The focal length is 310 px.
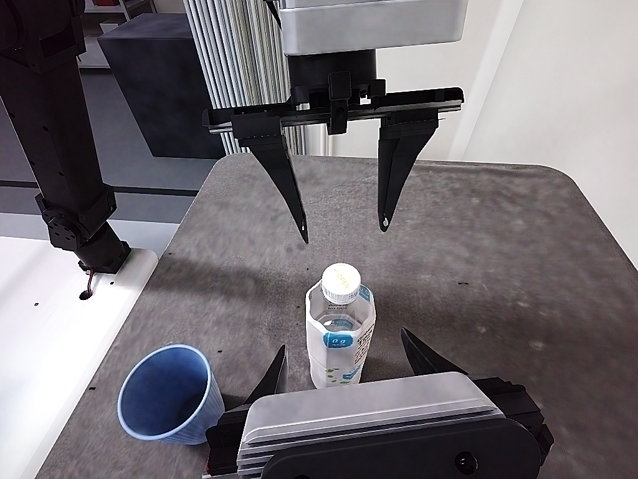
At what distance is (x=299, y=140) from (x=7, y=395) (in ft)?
4.335

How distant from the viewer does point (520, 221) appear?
567 millimetres

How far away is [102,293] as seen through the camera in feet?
1.573

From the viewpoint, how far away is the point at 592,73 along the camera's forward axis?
62.1 cm

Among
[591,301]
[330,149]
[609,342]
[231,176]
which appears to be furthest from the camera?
[330,149]

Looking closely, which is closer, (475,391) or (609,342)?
(475,391)

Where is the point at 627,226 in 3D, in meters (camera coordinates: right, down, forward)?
(0.512, -0.021, 0.516)

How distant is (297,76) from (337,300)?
0.156 metres

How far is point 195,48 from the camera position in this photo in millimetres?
1571

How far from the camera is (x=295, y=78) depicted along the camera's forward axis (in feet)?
0.628

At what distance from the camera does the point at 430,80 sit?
43.13 inches

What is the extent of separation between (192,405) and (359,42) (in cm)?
40.6

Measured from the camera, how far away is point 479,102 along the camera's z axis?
3.717 feet

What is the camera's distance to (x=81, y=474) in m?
0.331

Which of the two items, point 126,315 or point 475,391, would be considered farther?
point 126,315

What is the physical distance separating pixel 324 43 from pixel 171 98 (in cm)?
199.6

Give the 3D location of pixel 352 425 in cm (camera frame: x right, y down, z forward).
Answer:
(0.9, 5.1, 8.5)
